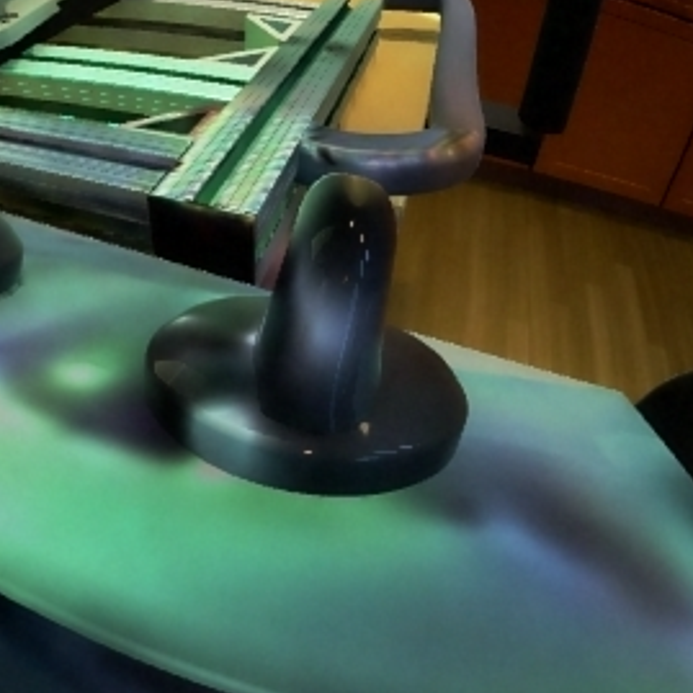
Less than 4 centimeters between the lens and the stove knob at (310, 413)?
no

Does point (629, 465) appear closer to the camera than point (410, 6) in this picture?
yes

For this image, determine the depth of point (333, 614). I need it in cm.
4 centimeters

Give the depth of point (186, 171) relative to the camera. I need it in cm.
19 centimeters

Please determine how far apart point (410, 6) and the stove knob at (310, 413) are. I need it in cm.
42 centimeters

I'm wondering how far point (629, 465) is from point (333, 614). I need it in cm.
6 centimeters

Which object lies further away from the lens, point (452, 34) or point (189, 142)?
point (452, 34)

